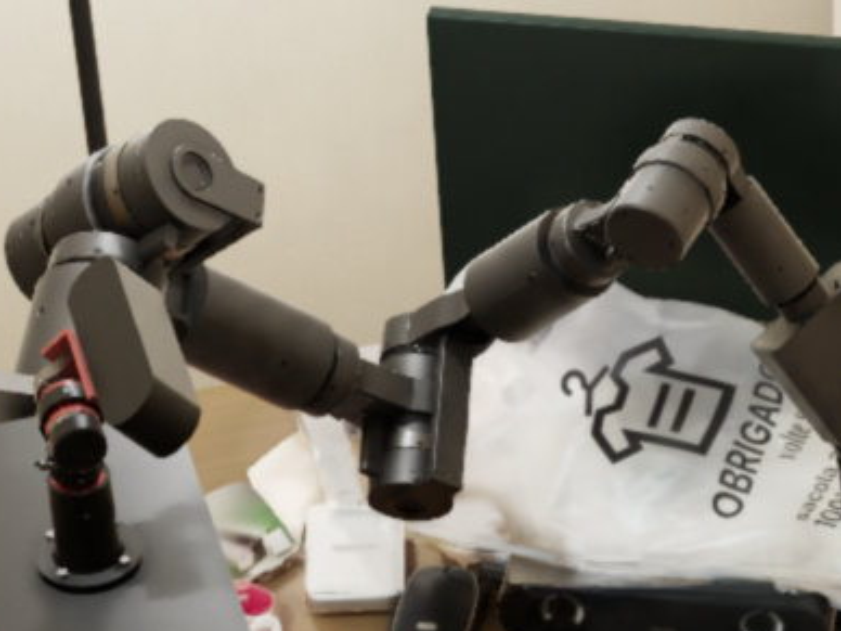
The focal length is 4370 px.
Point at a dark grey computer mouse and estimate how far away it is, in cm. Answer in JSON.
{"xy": [419, 610], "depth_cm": 344.4}
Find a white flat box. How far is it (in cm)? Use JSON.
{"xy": [350, 536], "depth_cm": 352.9}
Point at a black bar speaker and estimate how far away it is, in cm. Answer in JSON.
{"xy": [805, 623], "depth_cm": 335.6}
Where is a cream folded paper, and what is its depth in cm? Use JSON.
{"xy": [295, 469], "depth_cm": 360.1}
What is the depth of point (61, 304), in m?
3.00
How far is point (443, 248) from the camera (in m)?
3.63
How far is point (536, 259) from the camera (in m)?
3.16
